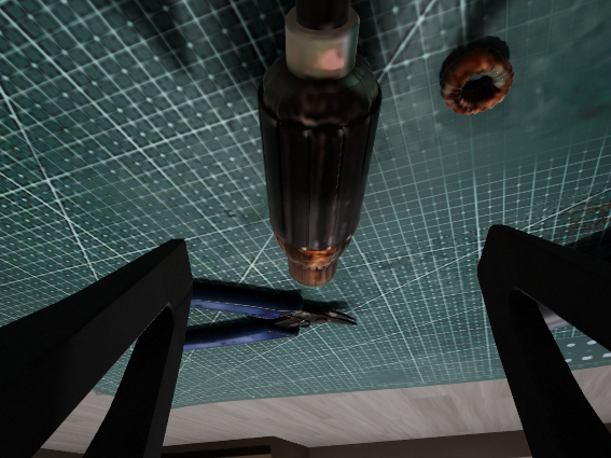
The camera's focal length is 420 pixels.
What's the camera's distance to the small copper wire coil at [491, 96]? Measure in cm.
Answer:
The z-distance from the camera to the small copper wire coil at [491, 96] is 11.0cm.
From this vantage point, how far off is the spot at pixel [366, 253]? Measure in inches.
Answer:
In this image, the depth of the spot at pixel [366, 253] is roughly 7.4in.
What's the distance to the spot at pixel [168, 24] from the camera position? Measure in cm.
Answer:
The spot at pixel [168, 24] is at a depth of 9.8cm.
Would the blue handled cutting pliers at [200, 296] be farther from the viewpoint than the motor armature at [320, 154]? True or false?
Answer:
true
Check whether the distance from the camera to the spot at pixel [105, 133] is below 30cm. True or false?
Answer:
true
